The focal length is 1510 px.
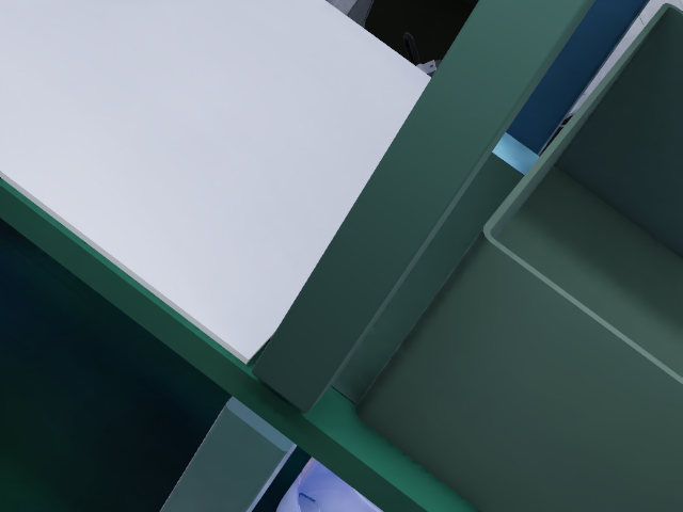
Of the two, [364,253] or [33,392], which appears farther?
[33,392]

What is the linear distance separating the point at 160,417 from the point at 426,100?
77.4 cm

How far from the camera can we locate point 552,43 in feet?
2.69

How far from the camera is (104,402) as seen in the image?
5.082ft

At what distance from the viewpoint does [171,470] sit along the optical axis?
152.8 centimetres

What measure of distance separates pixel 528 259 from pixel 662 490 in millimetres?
325

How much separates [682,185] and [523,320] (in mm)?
410

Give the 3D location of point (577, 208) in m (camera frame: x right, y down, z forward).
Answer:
(0.210, -0.042, 1.346)

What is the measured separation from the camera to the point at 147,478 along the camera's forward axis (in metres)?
1.51

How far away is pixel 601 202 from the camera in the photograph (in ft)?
4.48

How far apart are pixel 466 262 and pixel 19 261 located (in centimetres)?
78.2

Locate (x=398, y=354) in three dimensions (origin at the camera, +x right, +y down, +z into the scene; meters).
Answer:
(0.039, 0.068, 1.039)

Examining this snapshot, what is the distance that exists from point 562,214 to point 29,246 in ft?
2.04

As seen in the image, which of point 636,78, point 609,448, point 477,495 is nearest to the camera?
point 609,448

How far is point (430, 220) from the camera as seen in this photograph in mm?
917

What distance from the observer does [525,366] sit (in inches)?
38.91

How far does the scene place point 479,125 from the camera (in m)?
0.87

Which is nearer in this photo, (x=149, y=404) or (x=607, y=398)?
(x=607, y=398)

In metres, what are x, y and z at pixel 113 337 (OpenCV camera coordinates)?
(-0.243, 0.087, 1.610)

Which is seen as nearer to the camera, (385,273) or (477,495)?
(385,273)

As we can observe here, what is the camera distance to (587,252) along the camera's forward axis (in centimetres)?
131.0

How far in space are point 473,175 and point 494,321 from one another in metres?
0.11

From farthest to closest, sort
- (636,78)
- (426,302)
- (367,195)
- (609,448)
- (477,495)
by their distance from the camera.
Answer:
1. (636,78)
2. (426,302)
3. (477,495)
4. (609,448)
5. (367,195)
